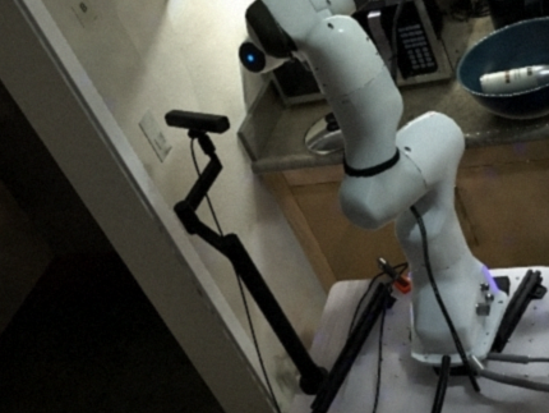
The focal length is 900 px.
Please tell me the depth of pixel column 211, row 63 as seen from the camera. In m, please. ~2.28 meters.
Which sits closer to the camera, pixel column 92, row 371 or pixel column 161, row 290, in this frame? Pixel column 161, row 290.
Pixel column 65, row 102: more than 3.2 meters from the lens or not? No.
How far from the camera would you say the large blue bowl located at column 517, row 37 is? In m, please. ~2.16 meters.
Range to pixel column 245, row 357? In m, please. ~2.30 meters.
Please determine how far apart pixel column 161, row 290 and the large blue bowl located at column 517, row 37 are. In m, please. ~1.04 meters.
